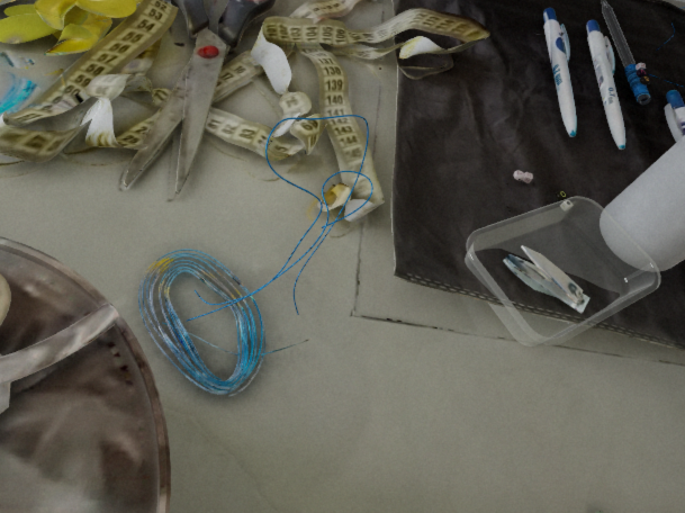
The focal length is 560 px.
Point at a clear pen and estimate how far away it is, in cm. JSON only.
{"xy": [632, 73], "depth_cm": 43.1}
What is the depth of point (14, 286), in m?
0.145
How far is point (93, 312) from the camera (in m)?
0.140
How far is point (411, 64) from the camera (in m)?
0.394
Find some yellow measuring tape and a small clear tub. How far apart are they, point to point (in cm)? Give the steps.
Yellow measuring tape: pixel (335, 97), depth ~ 36.3 cm
Small clear tub: pixel (548, 228), depth ~ 33.3 cm
Difference in the image plane ~ 14.8 cm
Depth difference = 36.3 - 33.3 = 3.0 cm
Total distance = sqrt(difference in the image plane**2 + depth difference**2) = sqrt(14.8**2 + 3.0**2) = 15.1 cm
